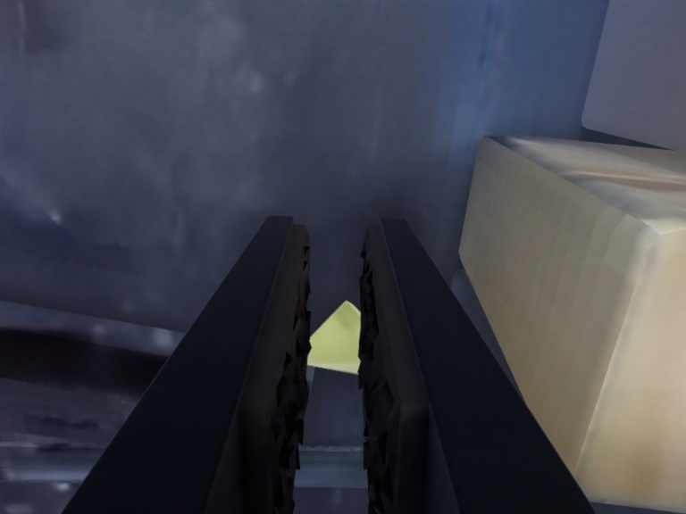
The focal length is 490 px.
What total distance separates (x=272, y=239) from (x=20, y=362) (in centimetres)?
6.4

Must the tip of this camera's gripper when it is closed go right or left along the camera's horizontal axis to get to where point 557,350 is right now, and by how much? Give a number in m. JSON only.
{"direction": "right", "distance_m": 0.020}

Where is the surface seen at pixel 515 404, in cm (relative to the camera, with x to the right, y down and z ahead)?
(1.2, 1.0, 3.5)

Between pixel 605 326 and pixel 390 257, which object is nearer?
pixel 605 326

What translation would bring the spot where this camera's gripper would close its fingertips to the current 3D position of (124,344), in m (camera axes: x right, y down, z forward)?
(-0.040, 0.011, 0.013)

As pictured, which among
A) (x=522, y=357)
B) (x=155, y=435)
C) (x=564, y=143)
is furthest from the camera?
(x=564, y=143)

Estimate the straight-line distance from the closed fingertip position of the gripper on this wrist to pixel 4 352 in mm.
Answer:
66

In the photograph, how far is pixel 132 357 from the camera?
9.3cm

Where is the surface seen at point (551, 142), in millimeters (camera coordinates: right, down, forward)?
(32, -18, 76)

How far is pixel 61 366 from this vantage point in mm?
95

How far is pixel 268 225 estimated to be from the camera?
72 mm

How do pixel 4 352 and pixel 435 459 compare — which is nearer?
pixel 435 459

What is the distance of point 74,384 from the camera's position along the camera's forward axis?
0.315ft

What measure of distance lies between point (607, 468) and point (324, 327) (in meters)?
0.061

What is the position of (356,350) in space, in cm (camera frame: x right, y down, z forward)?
(0.3, 1.8, 9.4)

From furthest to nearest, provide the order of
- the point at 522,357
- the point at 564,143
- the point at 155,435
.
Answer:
the point at 564,143 → the point at 522,357 → the point at 155,435

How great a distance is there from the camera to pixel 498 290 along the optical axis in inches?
2.48

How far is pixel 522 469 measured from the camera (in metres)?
0.029

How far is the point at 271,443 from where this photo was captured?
3.8cm

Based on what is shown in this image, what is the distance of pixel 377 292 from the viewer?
5.5 cm

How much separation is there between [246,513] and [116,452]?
0.52 inches

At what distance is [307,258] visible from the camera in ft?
0.232

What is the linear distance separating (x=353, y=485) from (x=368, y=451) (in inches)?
0.69

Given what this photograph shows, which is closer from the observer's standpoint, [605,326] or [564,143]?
[605,326]

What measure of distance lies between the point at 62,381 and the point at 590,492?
0.094 meters
